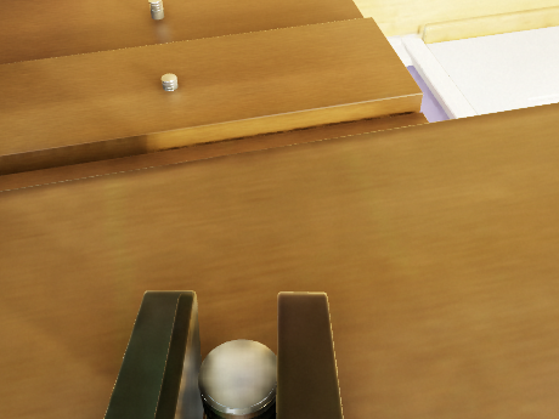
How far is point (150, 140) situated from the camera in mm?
425

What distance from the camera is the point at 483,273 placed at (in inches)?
4.56

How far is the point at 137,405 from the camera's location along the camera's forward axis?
0.213 feet

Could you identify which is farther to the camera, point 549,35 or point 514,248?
point 549,35

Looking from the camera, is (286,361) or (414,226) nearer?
(286,361)

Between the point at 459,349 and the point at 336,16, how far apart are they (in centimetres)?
48.7

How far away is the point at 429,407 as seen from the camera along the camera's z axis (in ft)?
0.321

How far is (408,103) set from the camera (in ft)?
1.486

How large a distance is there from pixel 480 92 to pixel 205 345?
3.822 feet

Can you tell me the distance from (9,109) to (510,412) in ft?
1.392

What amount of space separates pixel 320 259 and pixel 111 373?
42mm

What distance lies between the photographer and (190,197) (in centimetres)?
13.1

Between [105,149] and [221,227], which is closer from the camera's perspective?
[221,227]

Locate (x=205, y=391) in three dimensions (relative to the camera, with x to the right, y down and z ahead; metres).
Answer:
(-0.009, 0.023, 0.081)

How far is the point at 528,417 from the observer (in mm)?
96

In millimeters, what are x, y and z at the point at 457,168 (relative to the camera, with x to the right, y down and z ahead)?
(39, -9, 136)

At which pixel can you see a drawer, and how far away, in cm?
[207,85], 45.9 cm

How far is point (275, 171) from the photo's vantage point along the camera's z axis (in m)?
0.136
